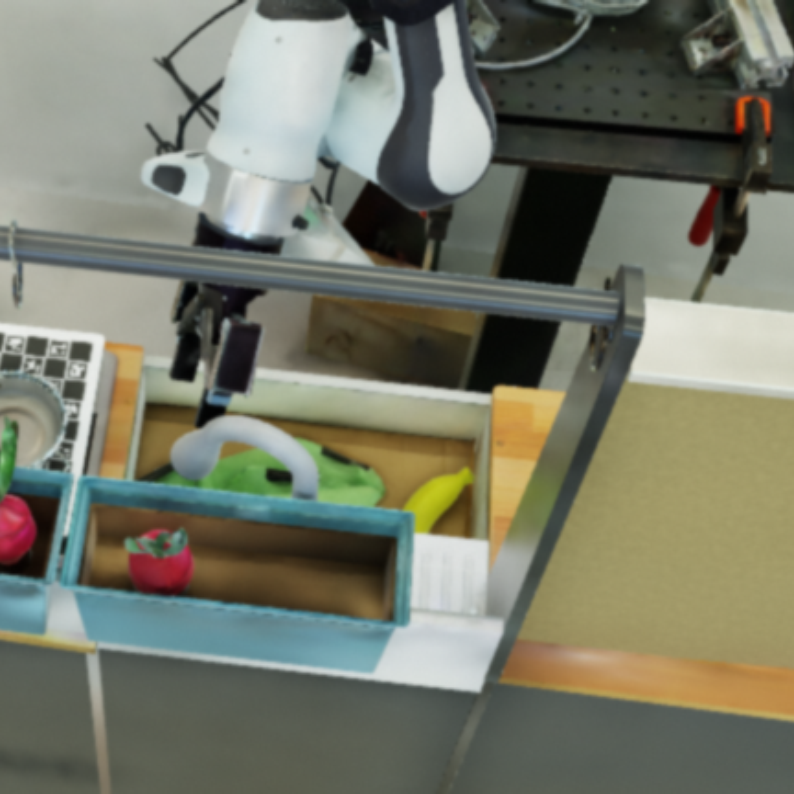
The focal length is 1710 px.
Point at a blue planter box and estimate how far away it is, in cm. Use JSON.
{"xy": [333, 612], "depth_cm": 133.8}
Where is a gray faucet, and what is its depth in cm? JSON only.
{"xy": [197, 456], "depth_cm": 135.2}
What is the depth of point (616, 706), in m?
1.449
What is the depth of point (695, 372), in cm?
102.5
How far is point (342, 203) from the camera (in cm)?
239.8
